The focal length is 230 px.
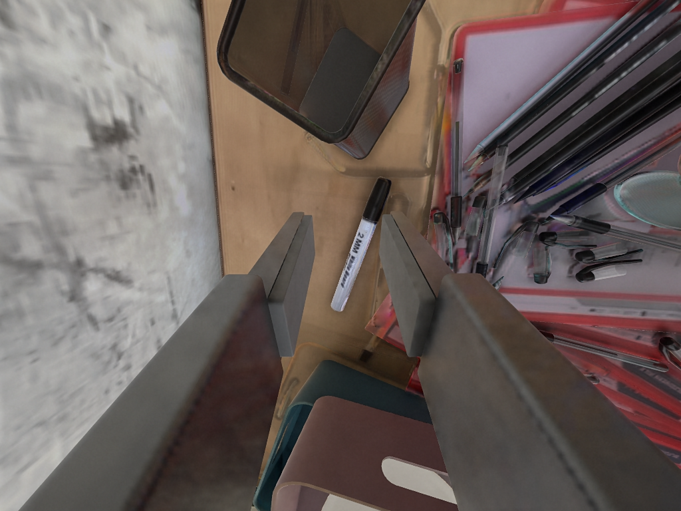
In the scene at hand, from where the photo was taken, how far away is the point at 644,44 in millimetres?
145

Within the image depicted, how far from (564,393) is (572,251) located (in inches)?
9.24

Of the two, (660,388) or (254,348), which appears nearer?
(254,348)

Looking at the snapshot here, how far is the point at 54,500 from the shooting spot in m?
0.016

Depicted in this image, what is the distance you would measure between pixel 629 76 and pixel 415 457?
0.294m

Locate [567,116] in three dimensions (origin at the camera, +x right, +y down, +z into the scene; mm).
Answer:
(155, -95, 154)

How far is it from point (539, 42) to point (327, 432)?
0.306 meters

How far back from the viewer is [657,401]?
8.31 inches

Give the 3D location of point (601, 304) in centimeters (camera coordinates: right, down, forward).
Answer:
(22.2, 4.2, 19.2)

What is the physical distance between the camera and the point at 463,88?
0.546 ft

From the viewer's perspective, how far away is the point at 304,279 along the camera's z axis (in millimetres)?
68

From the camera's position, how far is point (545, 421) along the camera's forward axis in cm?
2.0

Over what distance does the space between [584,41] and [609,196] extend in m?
0.108

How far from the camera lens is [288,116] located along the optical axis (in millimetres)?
112

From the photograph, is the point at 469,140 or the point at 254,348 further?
the point at 469,140

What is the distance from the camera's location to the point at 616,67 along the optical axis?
0.492 feet

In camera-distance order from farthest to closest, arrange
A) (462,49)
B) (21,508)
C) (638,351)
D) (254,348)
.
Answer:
(638,351) > (462,49) > (254,348) > (21,508)
